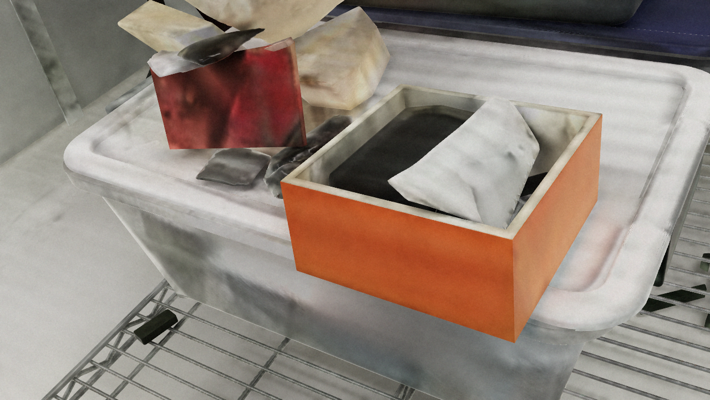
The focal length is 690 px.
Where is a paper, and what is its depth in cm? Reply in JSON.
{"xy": [504, 155], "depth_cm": 38.2}
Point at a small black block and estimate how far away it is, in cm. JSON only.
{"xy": [154, 324], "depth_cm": 61.9}
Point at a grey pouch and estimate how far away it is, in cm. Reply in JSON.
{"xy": [244, 168], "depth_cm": 48.5}
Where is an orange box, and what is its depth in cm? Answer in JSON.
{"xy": [443, 248], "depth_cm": 32.6}
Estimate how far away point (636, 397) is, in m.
0.665
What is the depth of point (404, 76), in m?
0.577
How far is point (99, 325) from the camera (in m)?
0.837
